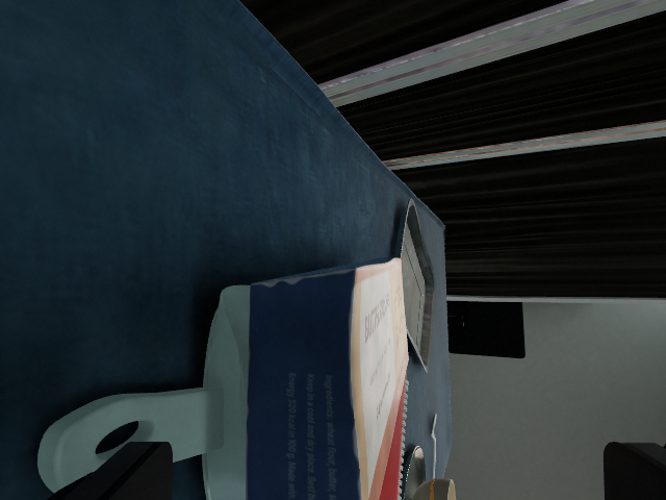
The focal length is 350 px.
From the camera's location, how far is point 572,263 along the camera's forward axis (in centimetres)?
97.3

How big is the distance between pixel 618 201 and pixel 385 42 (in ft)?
2.55

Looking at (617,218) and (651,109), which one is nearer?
(651,109)

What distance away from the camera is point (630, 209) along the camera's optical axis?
33.28 inches

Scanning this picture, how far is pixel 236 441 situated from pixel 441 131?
0.71 m

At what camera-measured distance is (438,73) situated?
1.489 feet

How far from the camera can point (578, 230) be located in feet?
3.00

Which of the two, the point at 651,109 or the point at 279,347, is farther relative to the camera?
the point at 651,109

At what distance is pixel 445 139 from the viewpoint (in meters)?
0.78

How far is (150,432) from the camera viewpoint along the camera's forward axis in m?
0.12

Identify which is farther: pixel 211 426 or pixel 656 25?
pixel 656 25

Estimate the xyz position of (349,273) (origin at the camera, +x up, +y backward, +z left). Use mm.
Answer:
(-7, -107, -5)

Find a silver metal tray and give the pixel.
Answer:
(413, 304)

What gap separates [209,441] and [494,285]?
1.11 metres

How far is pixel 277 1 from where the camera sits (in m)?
0.32

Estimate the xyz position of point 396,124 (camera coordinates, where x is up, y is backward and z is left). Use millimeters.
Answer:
(238, -663, -122)

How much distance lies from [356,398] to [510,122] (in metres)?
0.74

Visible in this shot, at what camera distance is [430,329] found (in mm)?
627
